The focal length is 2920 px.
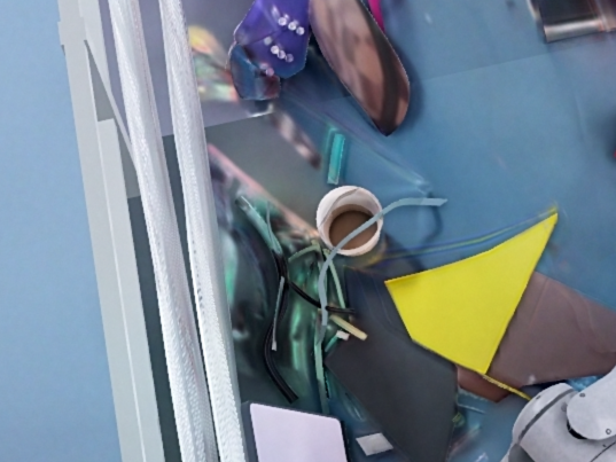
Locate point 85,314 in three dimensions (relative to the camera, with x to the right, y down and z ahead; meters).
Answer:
(-0.239, 0.090, 3.144)

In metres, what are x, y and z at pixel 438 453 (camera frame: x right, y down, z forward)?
(0.137, 0.233, 3.069)

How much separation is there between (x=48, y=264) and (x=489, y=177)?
486 millimetres

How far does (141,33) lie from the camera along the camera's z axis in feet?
10.496

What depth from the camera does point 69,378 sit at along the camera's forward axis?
312.3cm

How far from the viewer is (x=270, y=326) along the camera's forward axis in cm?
312.3

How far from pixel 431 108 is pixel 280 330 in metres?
0.299

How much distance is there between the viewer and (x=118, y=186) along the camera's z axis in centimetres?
292.6

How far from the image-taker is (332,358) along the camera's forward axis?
10.197ft

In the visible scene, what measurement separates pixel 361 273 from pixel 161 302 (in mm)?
519

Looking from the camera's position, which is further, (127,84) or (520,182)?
(520,182)

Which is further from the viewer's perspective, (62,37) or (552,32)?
(552,32)

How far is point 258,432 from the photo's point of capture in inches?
116.16

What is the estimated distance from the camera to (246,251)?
3154mm

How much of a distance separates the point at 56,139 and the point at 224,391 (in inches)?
23.16

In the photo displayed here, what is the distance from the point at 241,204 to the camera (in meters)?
3.160
